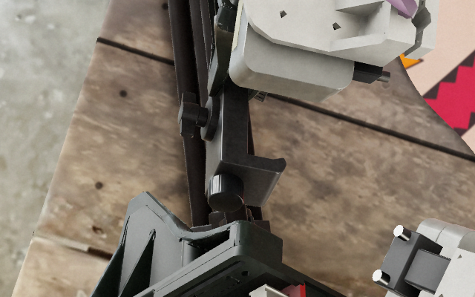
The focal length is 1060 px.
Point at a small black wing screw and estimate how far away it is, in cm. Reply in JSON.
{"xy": [188, 116], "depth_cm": 52.5}
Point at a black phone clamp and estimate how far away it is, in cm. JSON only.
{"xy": [234, 185], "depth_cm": 50.1}
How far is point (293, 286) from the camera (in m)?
0.381
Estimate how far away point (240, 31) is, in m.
0.385
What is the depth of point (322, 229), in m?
0.759
